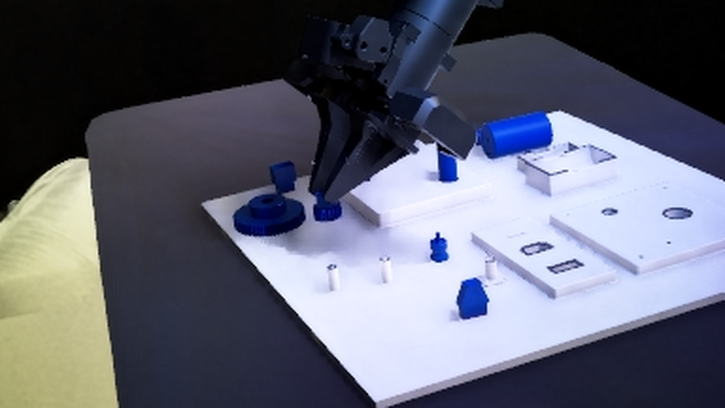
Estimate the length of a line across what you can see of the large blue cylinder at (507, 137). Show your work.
Real size ≈ 6.4 cm
Edges: (481, 143), (551, 127)
Apparent size = √((551 - 481)² + (143 - 127)²) = 72 px
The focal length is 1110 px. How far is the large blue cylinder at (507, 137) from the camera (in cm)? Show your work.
Depth = focal length · real size / apparent size = 1110 · 6.4 / 72 = 98.7 cm
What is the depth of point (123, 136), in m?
1.26
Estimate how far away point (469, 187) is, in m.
0.93
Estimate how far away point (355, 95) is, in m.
0.88
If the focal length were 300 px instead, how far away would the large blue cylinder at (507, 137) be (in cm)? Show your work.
Depth = focal length · real size / apparent size = 300 · 6.4 / 72 = 26.7 cm
